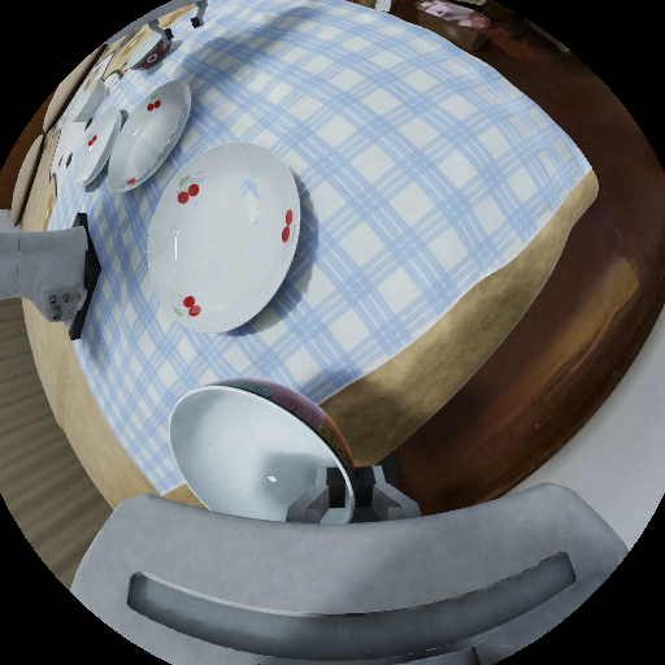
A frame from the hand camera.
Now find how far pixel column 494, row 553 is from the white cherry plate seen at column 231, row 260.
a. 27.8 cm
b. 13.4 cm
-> a
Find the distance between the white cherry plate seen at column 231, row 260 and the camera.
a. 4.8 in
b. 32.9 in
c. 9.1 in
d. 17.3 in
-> c
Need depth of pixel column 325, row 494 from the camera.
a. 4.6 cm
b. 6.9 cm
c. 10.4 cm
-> c
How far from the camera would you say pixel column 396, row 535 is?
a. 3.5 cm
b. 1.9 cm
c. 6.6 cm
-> c
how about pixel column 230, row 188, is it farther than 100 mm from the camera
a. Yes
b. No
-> a
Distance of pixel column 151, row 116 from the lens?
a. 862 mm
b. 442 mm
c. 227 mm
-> c
